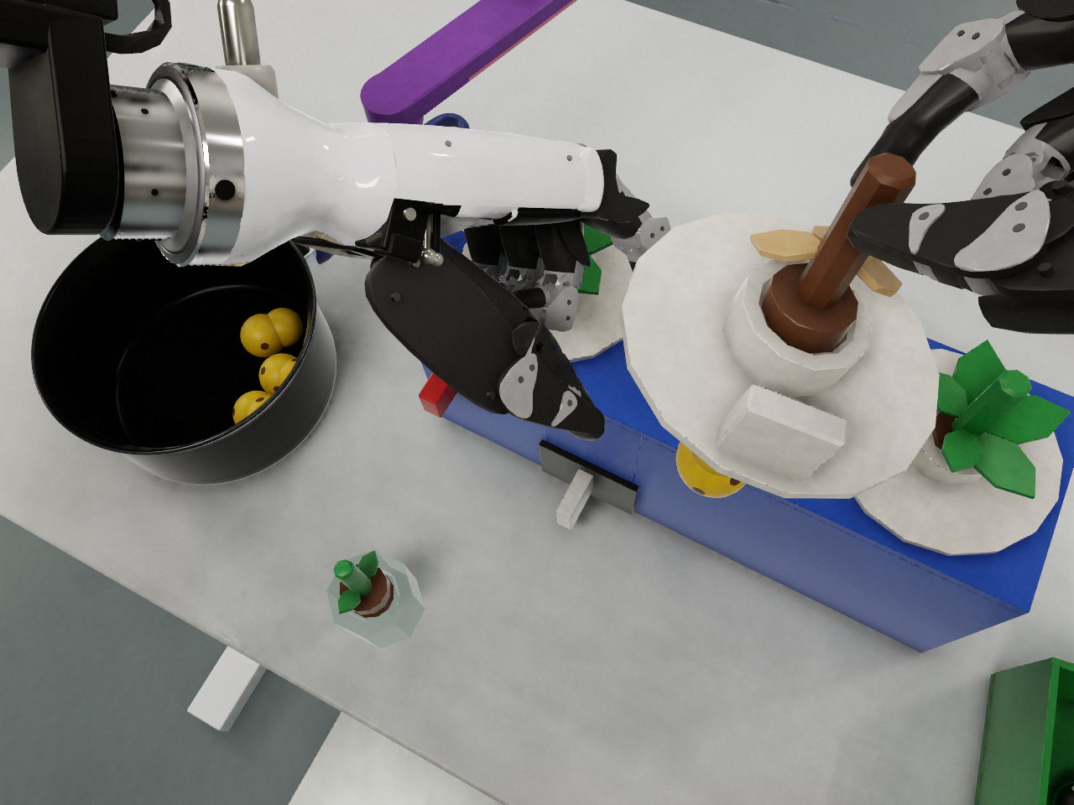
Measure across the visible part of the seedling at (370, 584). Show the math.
Real span ≈ 2.8 cm
Edge pixels: (339, 589), (390, 581)
Span in pixels = √((390 - 339)² + (589 - 581)²) = 52 px
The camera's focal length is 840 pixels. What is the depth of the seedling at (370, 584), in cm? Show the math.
Distance from the camera = focal length · real span / span in pixels = 840 · 2.8 / 52 = 45.2 cm
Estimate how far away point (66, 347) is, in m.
0.53
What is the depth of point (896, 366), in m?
0.27
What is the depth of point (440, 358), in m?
0.26
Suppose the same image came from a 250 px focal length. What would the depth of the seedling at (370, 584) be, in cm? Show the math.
Distance from the camera = focal length · real span / span in pixels = 250 · 2.8 / 52 = 13.5 cm
